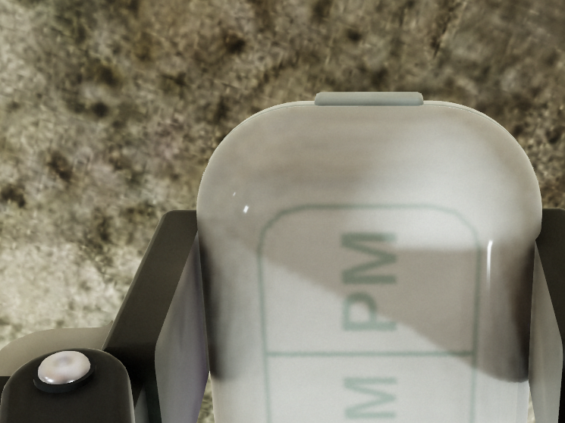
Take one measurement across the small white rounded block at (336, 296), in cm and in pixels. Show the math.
Real span ≈ 4.3 cm
Endpoints: (203, 296), (531, 296)
Apparent span = 531 - 203 = 328 px
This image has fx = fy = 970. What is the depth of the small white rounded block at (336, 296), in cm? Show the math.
Depth = focal length * real span / apparent span = 970 * 4.3 / 328 = 12.7 cm
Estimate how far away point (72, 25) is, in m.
0.24
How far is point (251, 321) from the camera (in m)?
0.12
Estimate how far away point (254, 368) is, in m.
0.13
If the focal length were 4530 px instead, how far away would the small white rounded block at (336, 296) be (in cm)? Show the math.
Depth = focal length * real span / apparent span = 4530 * 4.3 / 328 = 59.4 cm
